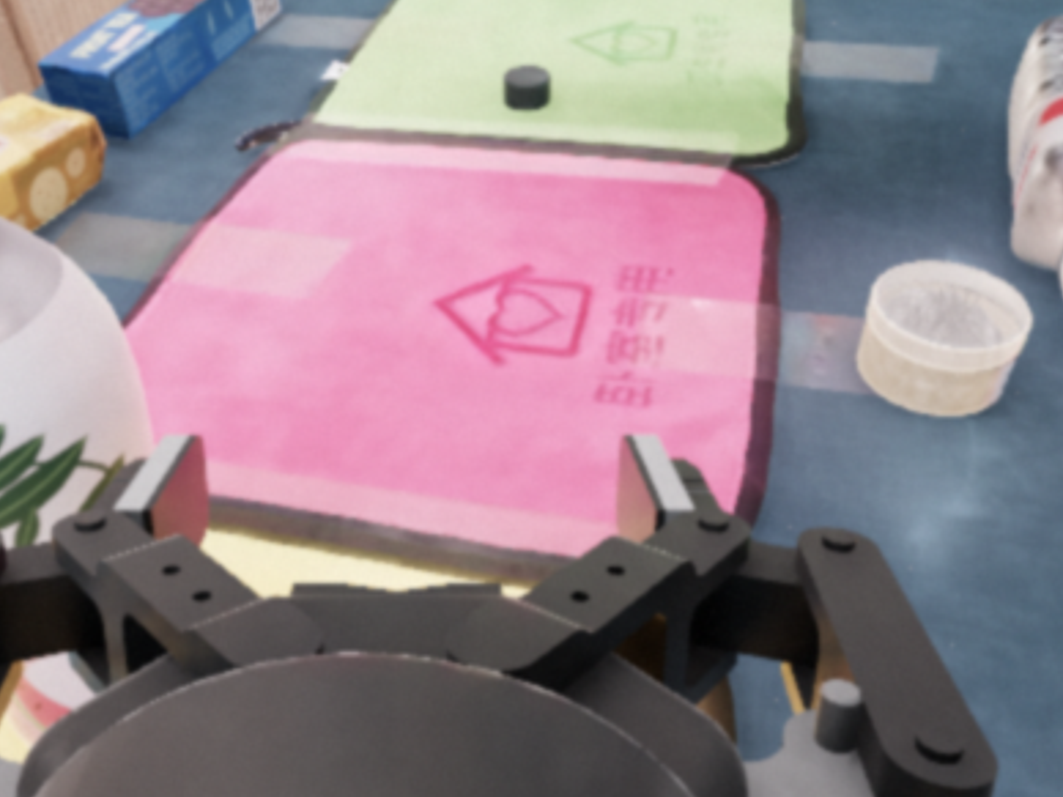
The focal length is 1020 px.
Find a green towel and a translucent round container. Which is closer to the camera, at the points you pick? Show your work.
Green towel: pixel (735, 45), depth ≈ 67.4 cm
Translucent round container: pixel (982, 393), depth ≈ 40.4 cm
Compare the depths: 40.4 < 67.4
Answer: translucent round container
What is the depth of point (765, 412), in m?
0.417
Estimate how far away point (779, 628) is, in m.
0.159
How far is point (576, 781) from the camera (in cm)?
7.8
